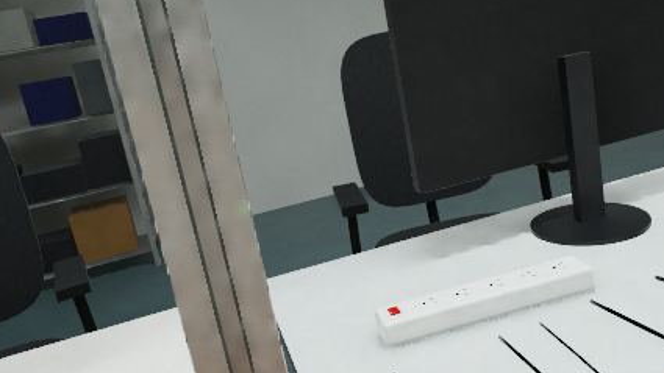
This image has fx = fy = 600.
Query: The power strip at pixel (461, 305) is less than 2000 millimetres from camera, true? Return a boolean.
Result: true
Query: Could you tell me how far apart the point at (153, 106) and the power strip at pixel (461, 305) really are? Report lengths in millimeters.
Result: about 612 millimetres
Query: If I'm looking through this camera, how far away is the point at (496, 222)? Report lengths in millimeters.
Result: about 1143 millimetres
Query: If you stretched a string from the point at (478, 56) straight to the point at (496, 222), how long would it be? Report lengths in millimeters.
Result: about 355 millimetres
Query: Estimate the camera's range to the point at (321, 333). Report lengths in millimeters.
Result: about 852 millimetres
